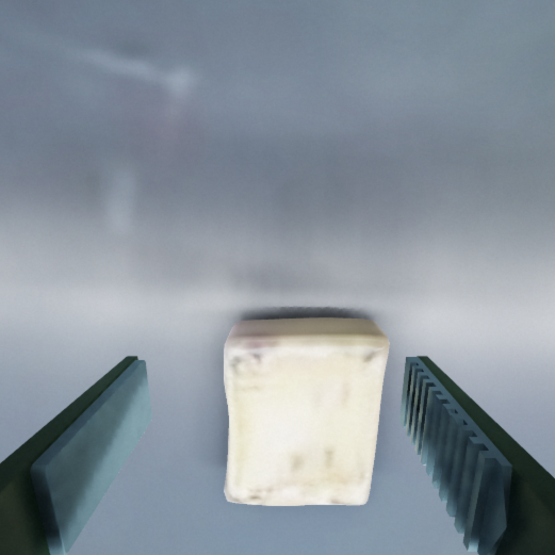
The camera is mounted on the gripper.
breadth of the cream block	2.8 inches
